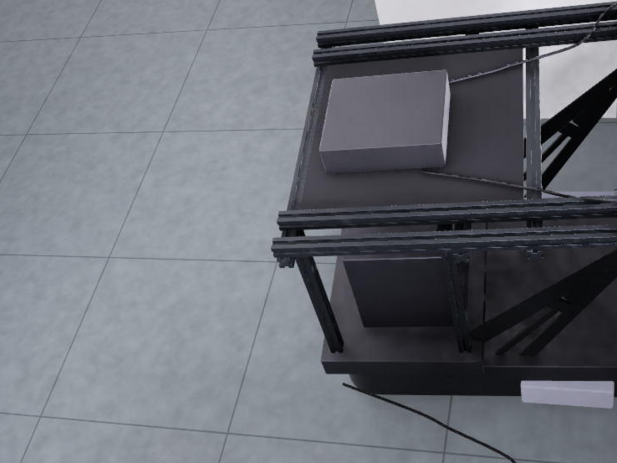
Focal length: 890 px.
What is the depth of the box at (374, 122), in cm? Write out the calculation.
Physical size ≈ 26.9 cm
Opposite edges: (323, 125), (448, 118)
Size in the image = √((448 − 323)² + (125 − 118)²) = 125 px
Distance = focal length × physical size / size in the image = 890 × 26.9 / 125 = 191.5 cm
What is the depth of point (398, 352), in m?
2.207
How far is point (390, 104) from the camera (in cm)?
193.4
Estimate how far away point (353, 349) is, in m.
2.242
